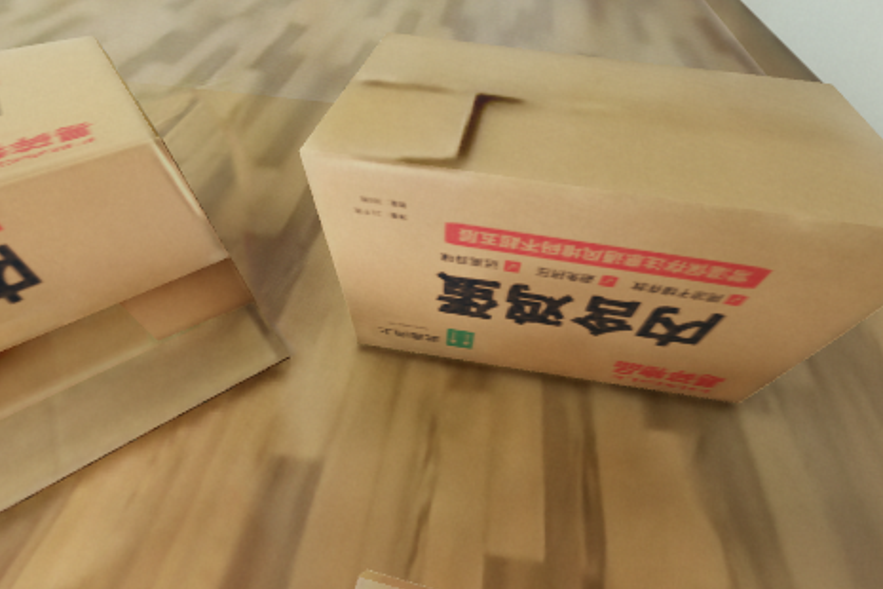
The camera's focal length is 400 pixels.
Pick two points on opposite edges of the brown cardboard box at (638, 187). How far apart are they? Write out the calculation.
True size ≈ 43.5 cm
Edge pixels: (616, 383), (653, 64)
Size in the image = sqrt((653 - 616)^2 + (383 - 64)^2) = 321 px
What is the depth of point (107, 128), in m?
0.453
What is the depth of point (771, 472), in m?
0.563
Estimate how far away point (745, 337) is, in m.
0.490
